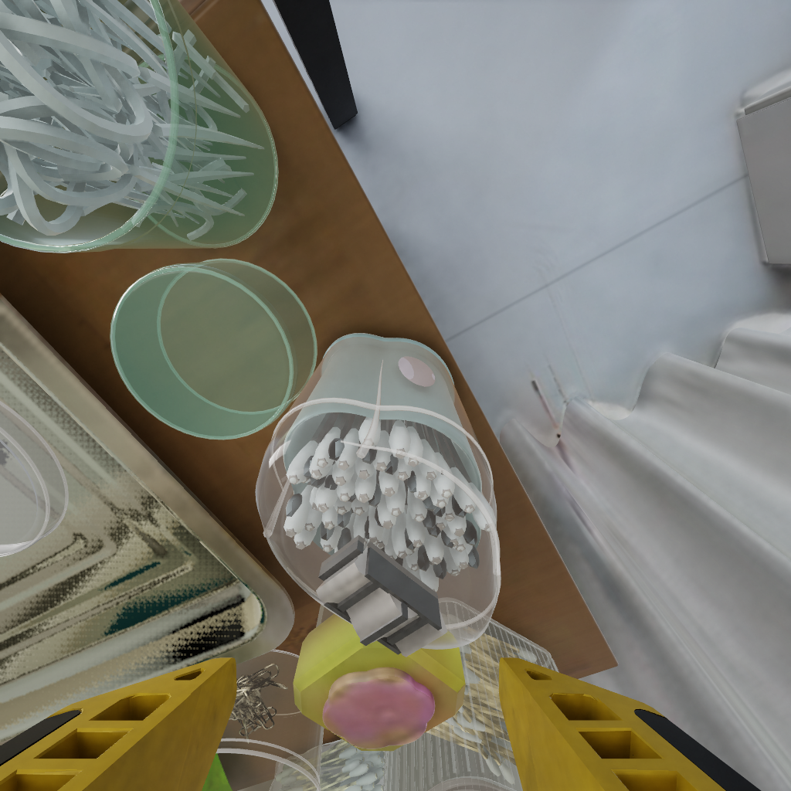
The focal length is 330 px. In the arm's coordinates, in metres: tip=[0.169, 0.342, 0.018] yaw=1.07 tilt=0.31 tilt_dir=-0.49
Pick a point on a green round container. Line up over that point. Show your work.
Green round container: pixel (231, 328)
Where the gripper would land: (370, 626)
Error right in the image ≈ -0.043 m
Error up in the image ≈ 0.096 m
Image right, in the arm's axes = (cos(yaw), sin(yaw)) = (cos(1.07), sin(1.07)) = (0.480, 0.877)
Image up, in the arm's axes = (-sin(yaw), cos(yaw)) = (-0.877, 0.480)
Move = error right × image right + error up × image up = -0.043 × (0.480, 0.877) + 0.096 × (-0.877, 0.480) = (-0.105, 0.008) m
Target = tip + move = (0.169, 0.342) + (-0.105, 0.008) = (0.064, 0.350) m
Length of the move = √((-0.105)² + 0.008²) = 0.105 m
Already lined up (within 0.02 m)? 0.105 ≥ 0.02, so no
